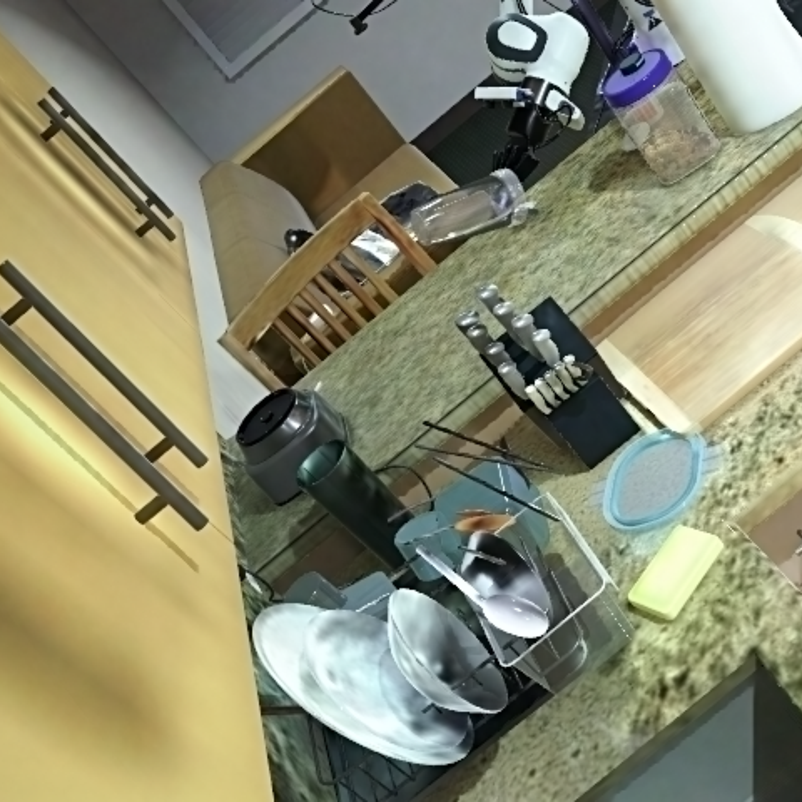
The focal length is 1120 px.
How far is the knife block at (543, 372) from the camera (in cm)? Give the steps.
True span ≈ 12.9 cm
Opposite edges: (511, 398), (586, 338)
Span in the image = √((586 − 511)² + (398 − 338)²) = 96 px
Depth = focal length × true span ÷ span in the image = 1120 × 12.9 ÷ 96 = 150.5 cm
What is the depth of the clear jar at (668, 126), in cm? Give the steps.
True span ≈ 14.2 cm
Opposite edges: (647, 95), (696, 168)
Span in the image = √((696 − 647)² + (168 − 95)²) = 88 px
Depth = focal length × true span ÷ span in the image = 1120 × 14.2 ÷ 88 = 180.7 cm
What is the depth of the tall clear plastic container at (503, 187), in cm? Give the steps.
True span ≈ 20.5 cm
Opposite edges: (412, 229), (524, 191)
Span in the image = √((524 − 412)² + (229 − 191)²) = 118 px
Depth = focal length × true span ÷ span in the image = 1120 × 20.5 ÷ 118 = 194.6 cm
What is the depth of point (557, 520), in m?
1.370
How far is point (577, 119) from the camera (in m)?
1.993
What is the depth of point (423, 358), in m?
1.878
